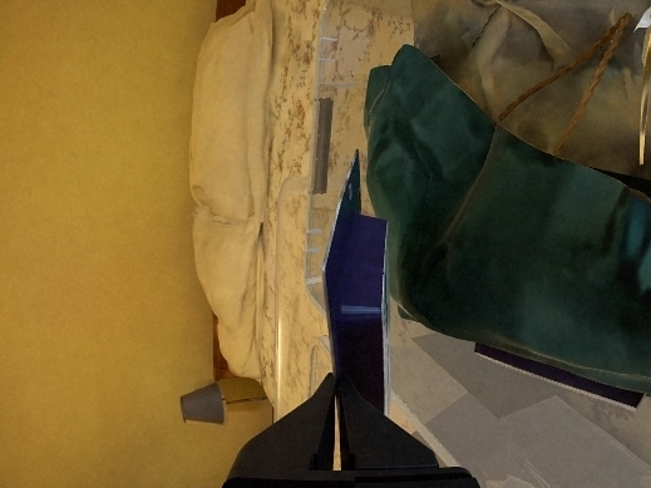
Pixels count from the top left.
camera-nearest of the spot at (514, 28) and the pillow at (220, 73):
the spot at (514, 28)
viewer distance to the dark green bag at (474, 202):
9.0in
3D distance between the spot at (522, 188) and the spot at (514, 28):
6.0in
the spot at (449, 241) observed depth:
9.7in
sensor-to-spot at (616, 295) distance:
5.9in
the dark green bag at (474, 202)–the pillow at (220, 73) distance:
60.0in
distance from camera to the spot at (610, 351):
6.8in
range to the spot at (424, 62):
12.4in
